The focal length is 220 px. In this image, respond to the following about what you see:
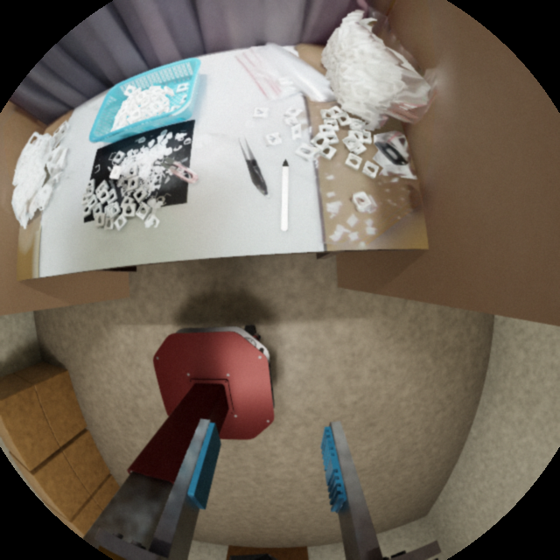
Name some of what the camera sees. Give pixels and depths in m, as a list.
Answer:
- blue plastic basket [157,76]: 0.346 m
- tweezers [257,174]: 0.383 m
- black mat [115,147]: 0.386 m

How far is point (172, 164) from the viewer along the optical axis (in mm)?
380

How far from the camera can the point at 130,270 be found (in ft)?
3.538

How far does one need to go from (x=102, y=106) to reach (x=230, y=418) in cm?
120.1

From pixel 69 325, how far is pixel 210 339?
1352mm

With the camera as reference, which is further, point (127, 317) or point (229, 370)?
point (127, 317)

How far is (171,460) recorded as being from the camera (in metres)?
0.365

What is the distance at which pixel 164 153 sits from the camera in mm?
383

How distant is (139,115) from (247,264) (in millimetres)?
861

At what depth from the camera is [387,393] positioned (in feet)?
3.785

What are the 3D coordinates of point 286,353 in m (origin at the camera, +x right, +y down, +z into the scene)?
(0.035, 0.387, 1.147)

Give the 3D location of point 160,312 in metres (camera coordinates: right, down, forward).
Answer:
(-0.677, 0.186, 1.141)

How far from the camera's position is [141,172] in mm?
383

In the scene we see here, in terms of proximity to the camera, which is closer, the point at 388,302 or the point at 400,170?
the point at 400,170

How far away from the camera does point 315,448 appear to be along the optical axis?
45.51 inches

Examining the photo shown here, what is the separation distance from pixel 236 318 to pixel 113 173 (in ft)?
2.953

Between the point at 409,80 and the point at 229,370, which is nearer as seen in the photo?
the point at 409,80

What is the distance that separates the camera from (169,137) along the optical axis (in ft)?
1.261
